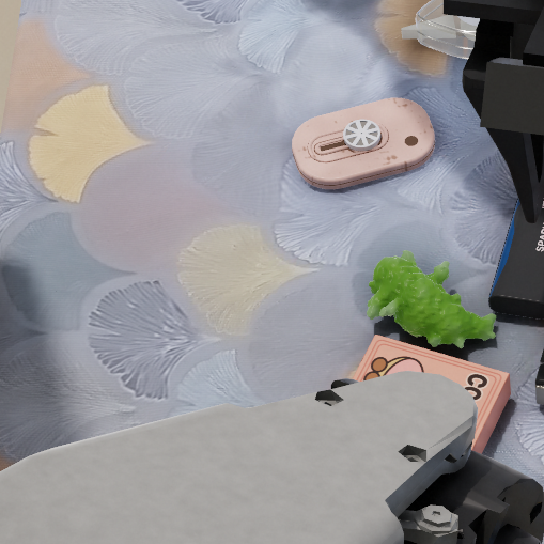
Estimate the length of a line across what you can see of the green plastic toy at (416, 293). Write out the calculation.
Real span ≈ 5.0 cm
Edge pixels: (373, 274), (493, 327)
Apparent span = √((493 - 373)² + (327 - 274)²) = 131 px
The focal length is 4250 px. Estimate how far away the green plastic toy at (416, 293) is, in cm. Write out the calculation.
Depth = focal length × real span / apparent span = 4250 × 5.0 / 131 = 162.2 cm
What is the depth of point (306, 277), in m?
1.624
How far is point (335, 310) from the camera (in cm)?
161.4
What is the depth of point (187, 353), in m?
1.603
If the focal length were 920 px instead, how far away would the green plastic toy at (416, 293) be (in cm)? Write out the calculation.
Depth = focal length × real span / apparent span = 920 × 5.0 / 131 = 35.1 cm
